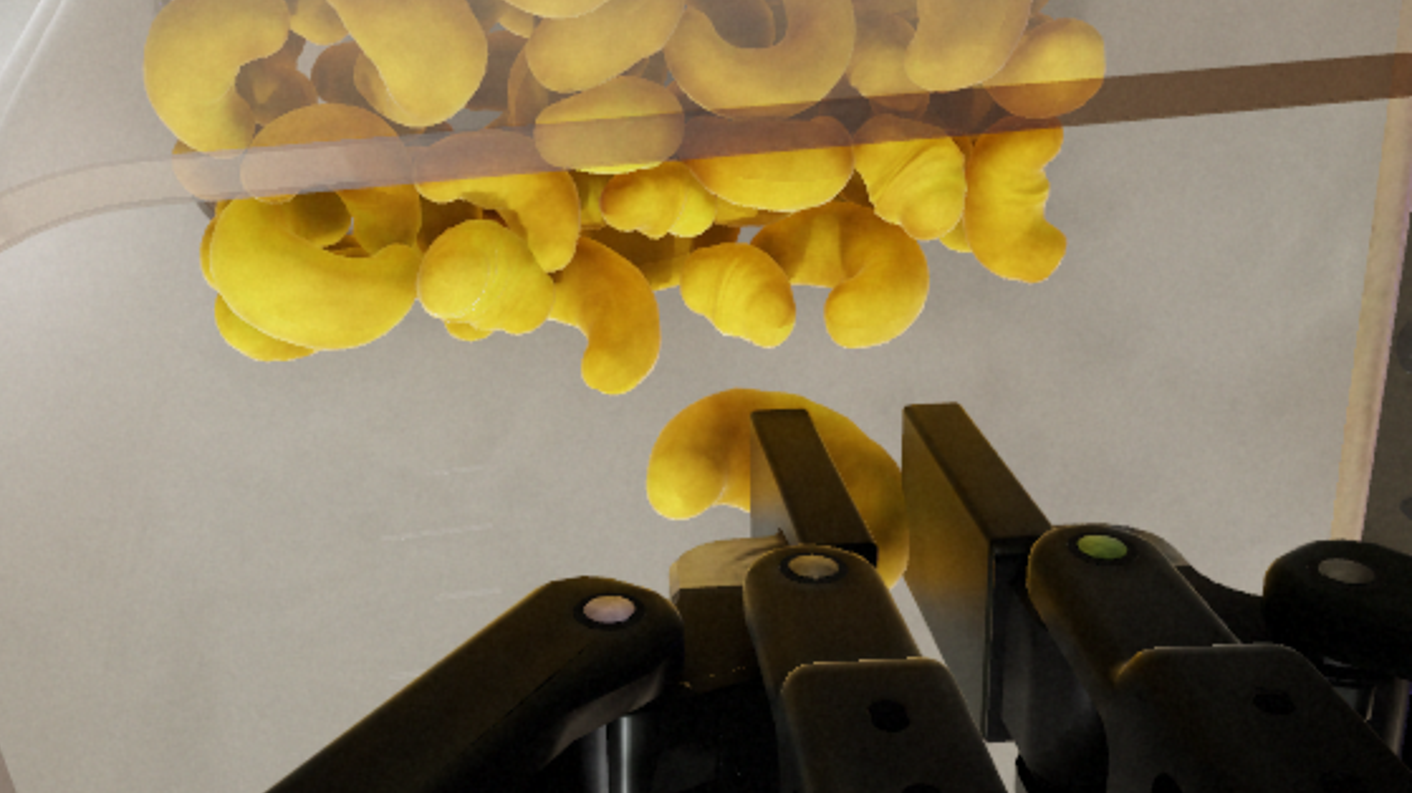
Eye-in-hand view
Taking its longest dimension, the snack puff located at (746, 284) measures about 21mm.
A gripper closing on the snack puff located at (746, 284) needs an opening of about 15mm.
